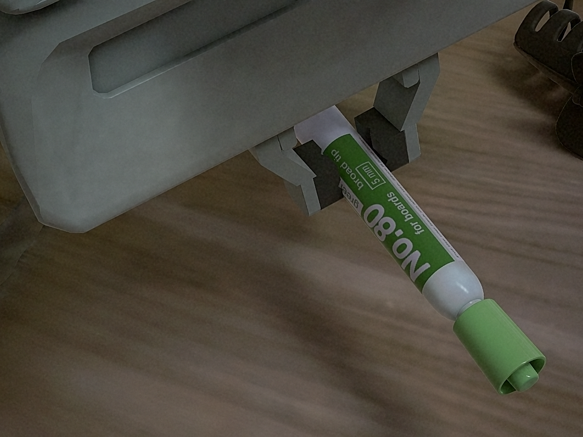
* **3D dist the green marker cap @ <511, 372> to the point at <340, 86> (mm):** 97
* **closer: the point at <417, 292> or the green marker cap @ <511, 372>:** green marker cap @ <511, 372>
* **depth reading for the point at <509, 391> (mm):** 275
